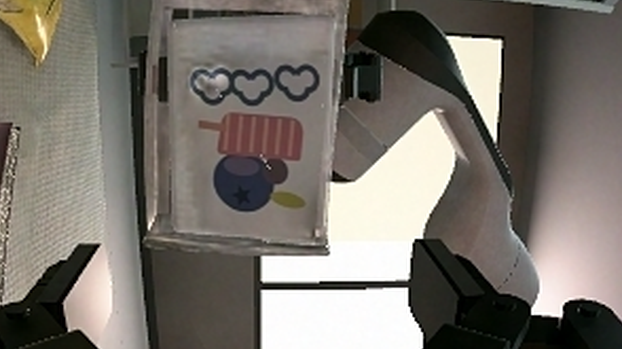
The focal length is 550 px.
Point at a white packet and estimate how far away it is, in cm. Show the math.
Pixel: (259, 176)
Opposite edges: (146, 92), (338, 102)
Size in the image = √((338 − 146)² + (102 − 92)²) = 192 px
Actual size ≈ 8.6 cm
Depth = focal length × actual size / size in the image = 550 × 8.6 / 192 = 24.6 cm
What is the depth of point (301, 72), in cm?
23.4
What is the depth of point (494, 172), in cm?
52.5
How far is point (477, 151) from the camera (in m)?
0.512
